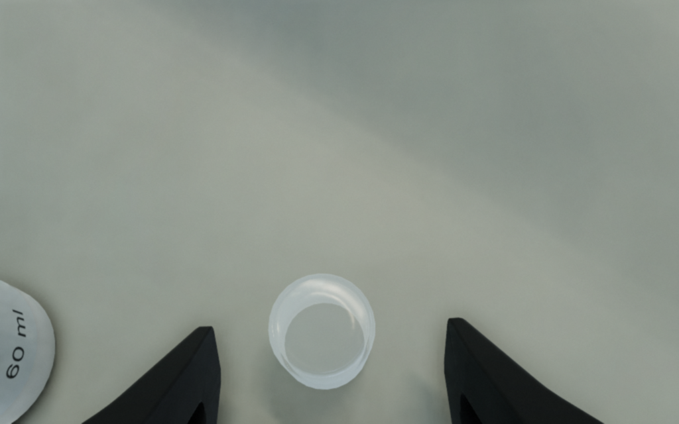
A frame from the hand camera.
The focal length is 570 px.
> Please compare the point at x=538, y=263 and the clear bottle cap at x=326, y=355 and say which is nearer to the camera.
clear bottle cap at x=326, y=355
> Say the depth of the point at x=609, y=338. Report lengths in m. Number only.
0.139
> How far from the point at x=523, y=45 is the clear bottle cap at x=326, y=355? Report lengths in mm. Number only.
111
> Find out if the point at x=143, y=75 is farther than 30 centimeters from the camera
no
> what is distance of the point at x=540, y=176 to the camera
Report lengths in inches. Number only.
6.1
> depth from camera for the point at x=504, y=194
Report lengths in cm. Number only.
15.2
